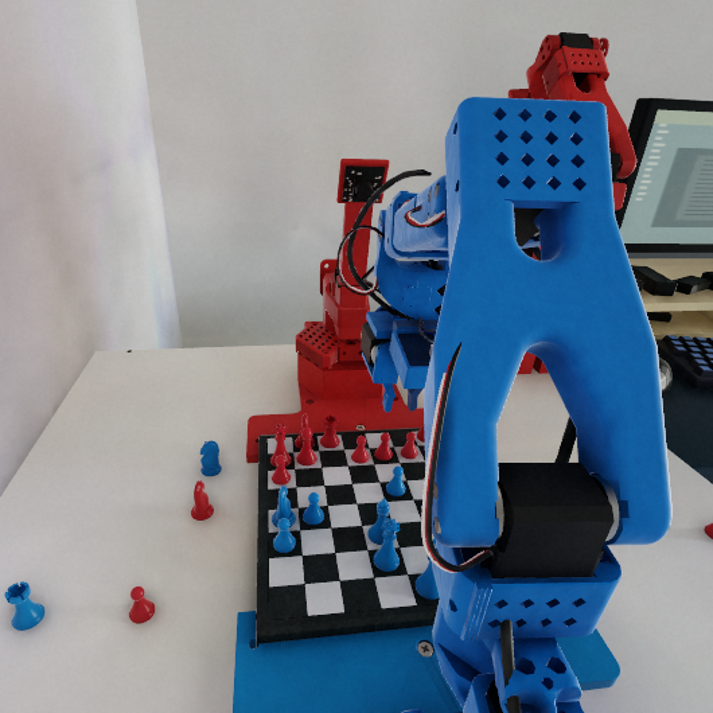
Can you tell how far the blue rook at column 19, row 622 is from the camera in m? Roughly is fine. 0.27 m.
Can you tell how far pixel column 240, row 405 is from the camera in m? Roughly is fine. 0.49 m.
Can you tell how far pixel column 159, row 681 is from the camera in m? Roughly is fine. 0.25 m.
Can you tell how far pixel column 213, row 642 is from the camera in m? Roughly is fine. 0.27 m.
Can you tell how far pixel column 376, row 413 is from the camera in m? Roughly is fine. 0.48 m.
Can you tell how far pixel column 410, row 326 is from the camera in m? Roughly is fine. 0.34 m.
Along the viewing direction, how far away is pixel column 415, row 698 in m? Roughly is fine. 0.24 m.
